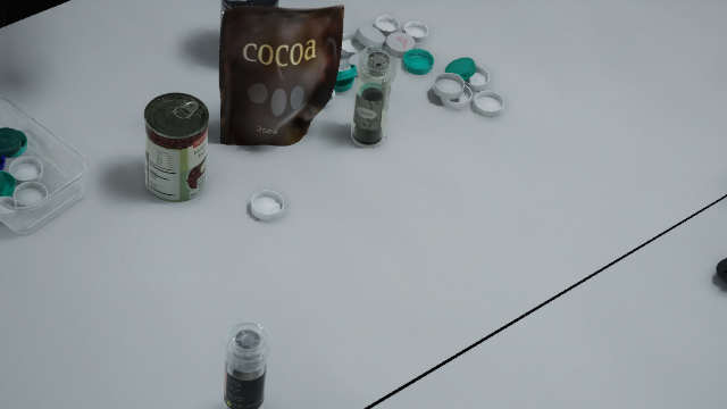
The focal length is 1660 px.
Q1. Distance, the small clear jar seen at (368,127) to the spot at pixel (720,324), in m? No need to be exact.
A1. around 0.5 metres

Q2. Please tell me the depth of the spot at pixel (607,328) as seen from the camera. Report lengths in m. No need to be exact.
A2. around 1.9 metres

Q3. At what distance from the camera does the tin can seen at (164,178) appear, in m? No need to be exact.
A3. around 1.9 metres

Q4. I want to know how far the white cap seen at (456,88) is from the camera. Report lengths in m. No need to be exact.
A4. around 2.1 metres

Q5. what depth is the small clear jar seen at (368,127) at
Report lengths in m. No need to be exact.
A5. around 2.0 metres

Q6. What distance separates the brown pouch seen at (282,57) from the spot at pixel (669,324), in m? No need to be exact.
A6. around 0.6 metres

